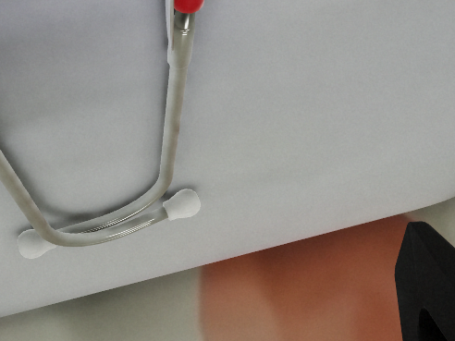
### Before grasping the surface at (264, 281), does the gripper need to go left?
No.

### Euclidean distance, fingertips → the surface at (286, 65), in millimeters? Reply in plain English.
The distance separating the surface at (286, 65) from the fingertips is 112 mm.

